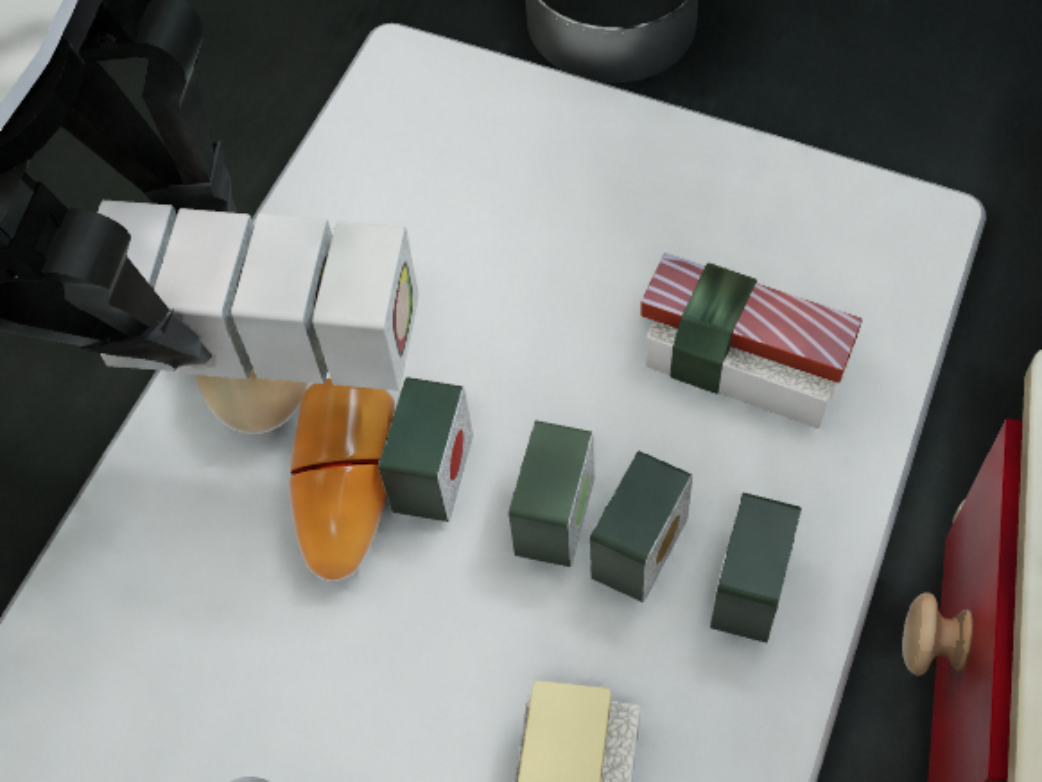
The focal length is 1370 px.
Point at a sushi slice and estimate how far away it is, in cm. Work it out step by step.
Position in the image: (555, 524)
Opposite edges: (535, 559), (568, 426)
Apparent size = √((568 − 535)² + (559 − 426)²) = 137 px
Physical size ≈ 4.9 cm
Distance = focal length × physical size ÷ apparent size = 1370 × 4.9 ÷ 137 = 49.0 cm
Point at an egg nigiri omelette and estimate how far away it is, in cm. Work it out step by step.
Position in the image: (551, 761)
Opposite edges: (520, 769), (600, 779)
Apparent size = √((600 − 520)² + (779 − 769)²) = 81 px
Physical size ≈ 2.4 cm
Distance = focal length × physical size ÷ apparent size = 1370 × 2.4 ÷ 81 = 40.6 cm
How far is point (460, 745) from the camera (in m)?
0.447
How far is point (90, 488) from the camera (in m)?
0.485
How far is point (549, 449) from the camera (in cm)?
46.0
